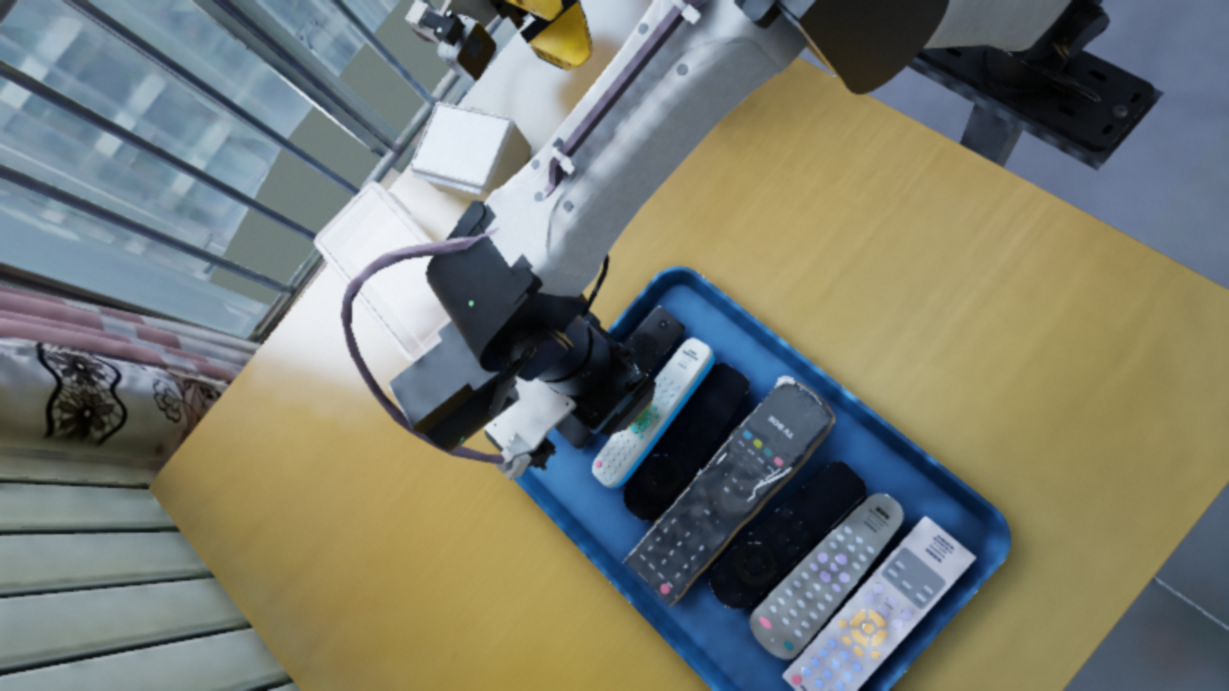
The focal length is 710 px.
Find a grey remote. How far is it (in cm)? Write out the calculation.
Position in the image: (791, 608)
Opposite edges: (761, 645), (900, 507)
Size in the image = sqrt((900 - 761)**2 + (645 - 507)**2) = 196 px
Actual size ~ 15.7 cm
Distance from the camera = focal length * actual size / size in the image = 710 * 15.7 / 196 = 56.9 cm
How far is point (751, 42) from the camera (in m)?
0.316
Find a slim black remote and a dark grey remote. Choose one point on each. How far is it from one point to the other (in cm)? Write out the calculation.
Slim black remote: pixel (644, 495), depth ~ 62.5 cm
Dark grey remote: pixel (767, 466), depth ~ 59.2 cm
Offset across the image ~ 10.6 cm
Depth offset = 62.5 - 59.2 = 3.3 cm
Total distance = sqrt(offset across the image**2 + depth offset**2) = sqrt(10.6**2 + 3.3**2) = 11.1 cm
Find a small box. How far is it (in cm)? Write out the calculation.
Position in the image: (458, 160)
Opposite edges: (455, 195), (488, 112)
Size in the image = sqrt((488 - 455)**2 + (195 - 112)**2) = 89 px
Actual size ~ 9.5 cm
Distance from the camera = focal length * actual size / size in the image = 710 * 9.5 / 89 = 75.8 cm
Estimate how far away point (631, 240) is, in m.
0.707
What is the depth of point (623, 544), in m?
0.636
